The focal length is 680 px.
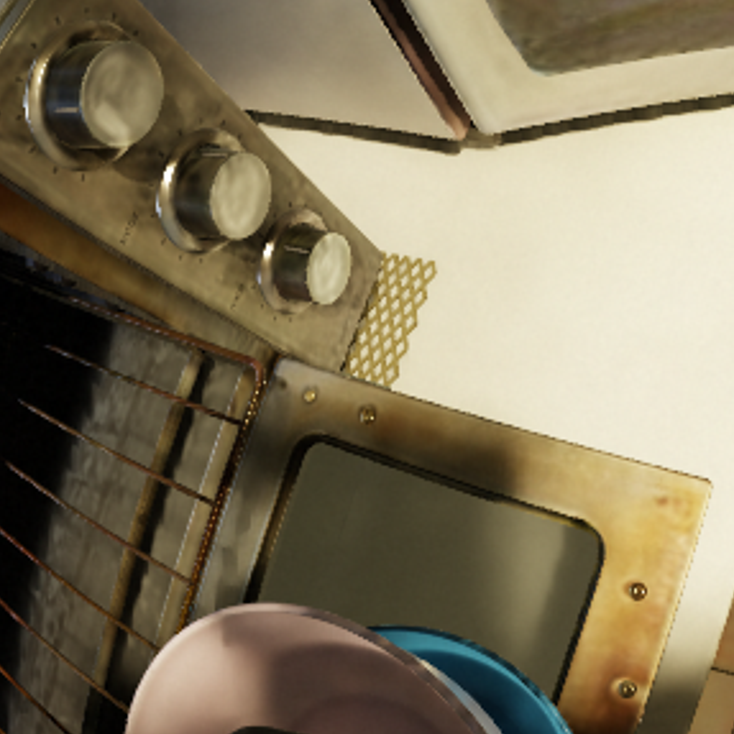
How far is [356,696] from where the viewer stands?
0.171 m

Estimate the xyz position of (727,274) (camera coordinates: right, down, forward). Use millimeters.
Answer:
(171, -44, 290)

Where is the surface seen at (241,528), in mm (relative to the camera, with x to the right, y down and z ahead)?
(-57, 69, 292)

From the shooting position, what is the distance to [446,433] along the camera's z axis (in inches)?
10.31

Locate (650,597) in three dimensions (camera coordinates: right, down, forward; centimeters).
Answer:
(9.4, 8.1, 21.1)

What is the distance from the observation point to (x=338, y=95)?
0.366 metres

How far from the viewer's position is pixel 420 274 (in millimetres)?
367

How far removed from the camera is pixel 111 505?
348mm

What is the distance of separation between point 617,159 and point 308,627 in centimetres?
29.0

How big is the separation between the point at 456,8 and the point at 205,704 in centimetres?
26.7

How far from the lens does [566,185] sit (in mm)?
344

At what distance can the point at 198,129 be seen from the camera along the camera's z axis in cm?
22.4

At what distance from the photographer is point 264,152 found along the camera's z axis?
0.254 m

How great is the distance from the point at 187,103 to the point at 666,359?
232 millimetres

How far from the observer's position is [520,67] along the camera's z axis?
289 millimetres
